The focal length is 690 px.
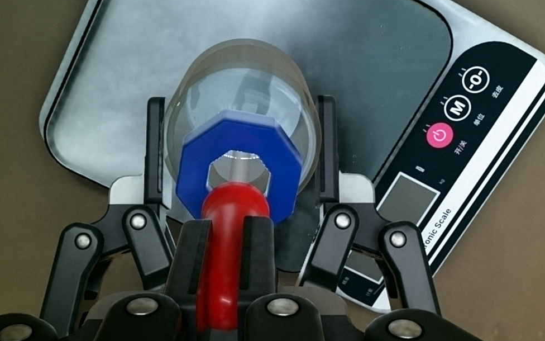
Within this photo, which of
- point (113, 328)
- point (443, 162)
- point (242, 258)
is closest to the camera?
point (113, 328)

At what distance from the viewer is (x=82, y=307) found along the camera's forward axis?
230 millimetres

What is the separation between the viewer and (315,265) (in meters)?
0.23

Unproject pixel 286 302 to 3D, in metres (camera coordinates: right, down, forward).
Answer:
(0.002, 0.021, 0.108)

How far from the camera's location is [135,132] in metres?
0.30

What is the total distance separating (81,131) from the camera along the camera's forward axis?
0.30 m

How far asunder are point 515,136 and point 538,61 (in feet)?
0.11

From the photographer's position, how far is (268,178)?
198 millimetres

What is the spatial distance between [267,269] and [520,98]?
0.21 m

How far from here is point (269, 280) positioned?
12.2 cm

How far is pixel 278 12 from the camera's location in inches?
11.05

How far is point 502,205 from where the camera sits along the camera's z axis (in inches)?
13.60

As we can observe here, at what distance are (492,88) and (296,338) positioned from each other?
22.9 centimetres

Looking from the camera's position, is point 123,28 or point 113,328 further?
point 123,28

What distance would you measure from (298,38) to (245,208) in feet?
0.45

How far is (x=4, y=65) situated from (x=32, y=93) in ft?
0.06

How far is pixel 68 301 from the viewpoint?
0.733ft

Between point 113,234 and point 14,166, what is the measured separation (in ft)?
0.42

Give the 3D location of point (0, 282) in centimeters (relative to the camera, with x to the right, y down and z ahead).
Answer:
(-14.2, 5.8, 35.8)

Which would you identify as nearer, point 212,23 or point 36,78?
point 212,23

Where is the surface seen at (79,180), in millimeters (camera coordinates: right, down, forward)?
(-95, 5, 339)

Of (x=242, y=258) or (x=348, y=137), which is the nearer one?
(x=242, y=258)

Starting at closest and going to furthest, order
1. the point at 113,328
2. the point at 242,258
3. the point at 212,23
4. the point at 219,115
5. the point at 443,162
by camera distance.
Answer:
the point at 113,328 < the point at 242,258 < the point at 219,115 < the point at 212,23 < the point at 443,162
